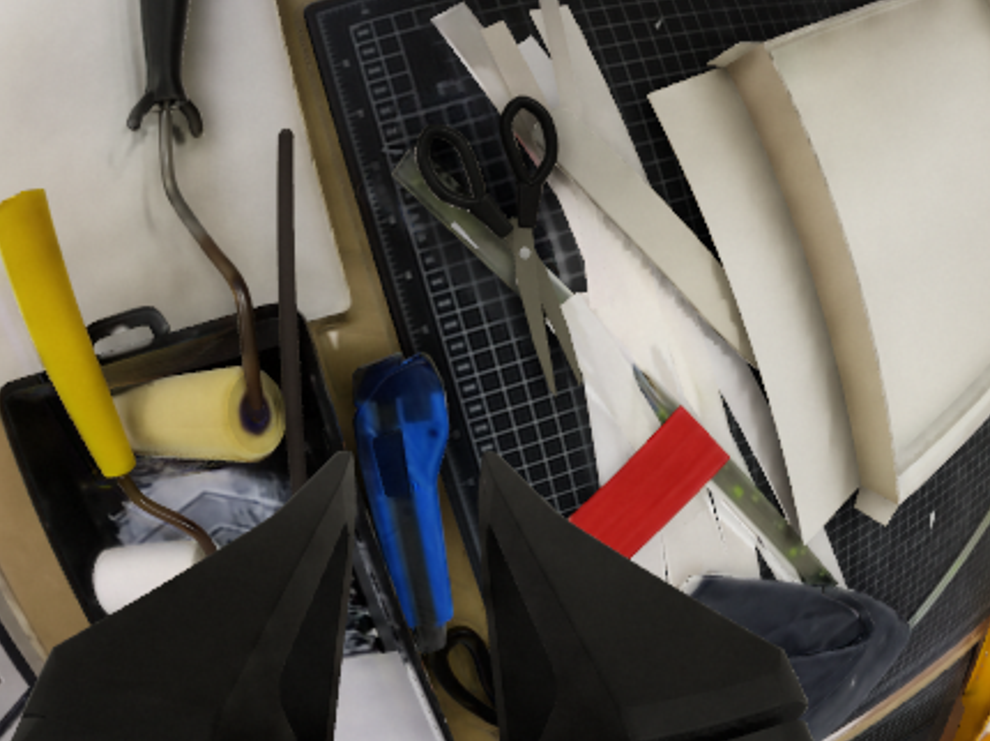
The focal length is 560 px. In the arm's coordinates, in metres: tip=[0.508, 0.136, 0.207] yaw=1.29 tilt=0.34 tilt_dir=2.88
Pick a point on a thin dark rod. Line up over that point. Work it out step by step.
Thin dark rod: pixel (282, 164)
Going straight down, the gripper lands at: (418, 363)
Gap right in the picture ~ -0.043 m
Gap up in the picture ~ 0.072 m
Picture right, in the arm's axes = (cos(yaw), sin(yaw)) = (cos(1.29), sin(1.29)) = (0.277, 0.961)
Picture up, in the arm's axes = (-sin(yaw), cos(yaw)) = (-0.961, 0.277)
Move = gap right * picture right + gap up * picture up = -0.043 * (0.277, 0.961) + 0.072 * (-0.961, 0.277) = (-0.081, -0.021) m
Target = tip + move = (0.508, 0.136) + (-0.081, -0.021) = (0.427, 0.115) m
Length of the move = sqrt((-0.081)**2 + (-0.021)**2) = 0.084 m
Already lined up (within 0.02 m)? 0.084 >= 0.02, so no
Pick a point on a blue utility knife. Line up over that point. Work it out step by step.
Blue utility knife: pixel (408, 396)
Going straight down, the gripper lands at: (418, 363)
Gap right in the picture ~ -0.004 m
Gap up in the picture ~ -0.015 m
Picture right, in the arm's axes = (cos(yaw), sin(yaw)) = (cos(1.29), sin(1.29)) = (0.277, 0.961)
Picture up, in the arm's axes = (-sin(yaw), cos(yaw)) = (-0.961, 0.277)
Move = gap right * picture right + gap up * picture up = -0.004 * (0.277, 0.961) + (-0.015) * (-0.961, 0.277) = (0.013, -0.008) m
Target = tip + move = (0.508, 0.136) + (0.013, -0.008) = (0.521, 0.128) m
Length of the move = sqrt(0.013**2 + (-0.008)**2) = 0.015 m
Already lined up (within 0.02 m)? 0.015 < 0.02, so yes
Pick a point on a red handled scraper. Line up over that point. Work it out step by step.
Red handled scraper: pixel (629, 500)
Going straight down, the gripper lands at: (418, 363)
Gap right in the picture ~ 0.103 m
Gap up in the picture ~ -0.069 m
Picture right, in the arm's axes = (cos(yaw), sin(yaw)) = (cos(1.29), sin(1.29)) = (0.277, 0.961)
Picture up, in the arm's axes = (-sin(yaw), cos(yaw)) = (-0.961, 0.277)
Move = gap right * picture right + gap up * picture up = 0.103 * (0.277, 0.961) + (-0.069) * (-0.961, 0.277) = (0.095, 0.080) m
Target = tip + move = (0.508, 0.136) + (0.095, 0.080) = (0.603, 0.216) m
Length of the move = sqrt(0.095**2 + 0.080**2) = 0.124 m
Already lined up (within 0.02 m)? 0.124 >= 0.02, so no
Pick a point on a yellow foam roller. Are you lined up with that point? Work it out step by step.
Yellow foam roller: pixel (196, 419)
Going straight down, the gripper lands at: (418, 363)
Gap right in the picture ~ -0.078 m
Gap up in the picture ~ -0.012 m
Picture right, in the arm's axes = (cos(yaw), sin(yaw)) = (cos(1.29), sin(1.29)) = (0.277, 0.961)
Picture up, in the arm's axes = (-sin(yaw), cos(yaw)) = (-0.961, 0.277)
Move = gap right * picture right + gap up * picture up = -0.078 * (0.277, 0.961) + (-0.012) * (-0.961, 0.277) = (-0.010, -0.078) m
Target = tip + move = (0.508, 0.136) + (-0.010, -0.078) = (0.498, 0.058) m
Length of the move = sqrt((-0.010)**2 + (-0.078)**2) = 0.079 m
Lined up (within 0.02 m)? 0.079 >= 0.02, so no
